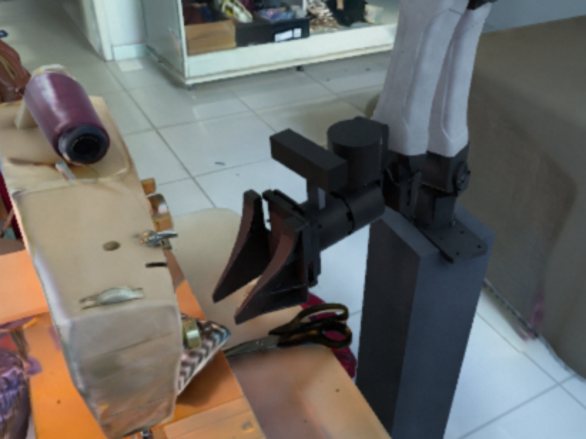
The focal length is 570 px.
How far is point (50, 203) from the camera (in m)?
0.416
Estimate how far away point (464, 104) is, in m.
0.754
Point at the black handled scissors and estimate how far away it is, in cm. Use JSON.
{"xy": [307, 334], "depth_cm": 67.2}
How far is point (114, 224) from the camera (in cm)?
40.0
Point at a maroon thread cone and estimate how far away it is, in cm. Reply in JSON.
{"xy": [46, 90], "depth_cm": 48.4}
